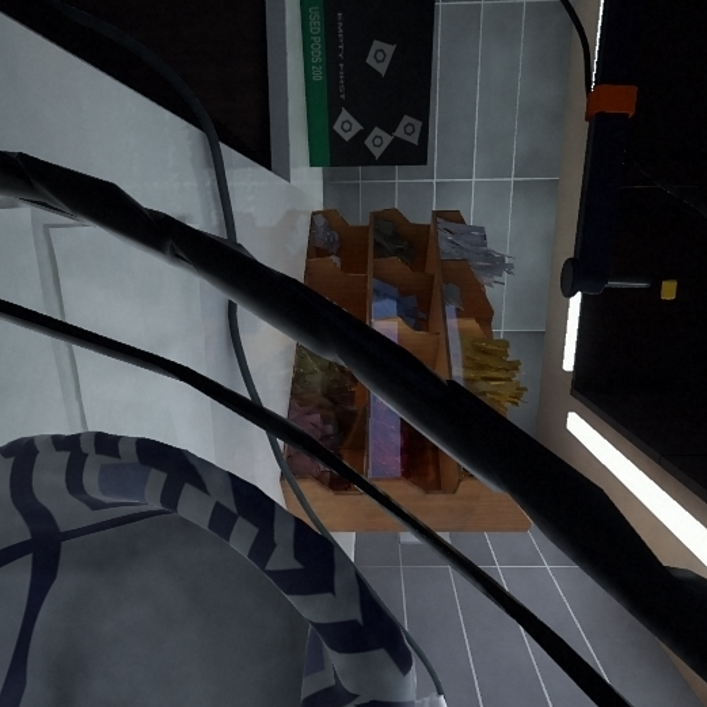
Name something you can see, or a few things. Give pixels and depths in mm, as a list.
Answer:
- pod carton [384,124]: 1183 mm

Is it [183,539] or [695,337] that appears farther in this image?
[695,337]

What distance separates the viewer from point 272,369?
756mm

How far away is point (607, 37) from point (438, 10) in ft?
3.88

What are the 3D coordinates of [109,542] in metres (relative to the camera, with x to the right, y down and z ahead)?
(-0.061, 0.047, 0.132)

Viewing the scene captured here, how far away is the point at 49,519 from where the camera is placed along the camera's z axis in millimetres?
115

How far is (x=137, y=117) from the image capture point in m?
0.34

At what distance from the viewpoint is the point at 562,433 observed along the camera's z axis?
1417mm

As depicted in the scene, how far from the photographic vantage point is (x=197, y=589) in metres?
0.13

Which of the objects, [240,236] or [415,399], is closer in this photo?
[415,399]

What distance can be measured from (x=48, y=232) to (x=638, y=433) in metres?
1.00

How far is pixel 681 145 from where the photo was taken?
3.844ft

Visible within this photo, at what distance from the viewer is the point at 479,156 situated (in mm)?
1508

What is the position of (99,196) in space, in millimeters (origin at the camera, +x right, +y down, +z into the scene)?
(-31, -19, 68)

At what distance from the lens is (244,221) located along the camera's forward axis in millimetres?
614

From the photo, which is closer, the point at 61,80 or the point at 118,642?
the point at 118,642

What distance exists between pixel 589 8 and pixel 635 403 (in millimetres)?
906

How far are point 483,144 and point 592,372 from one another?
667 mm
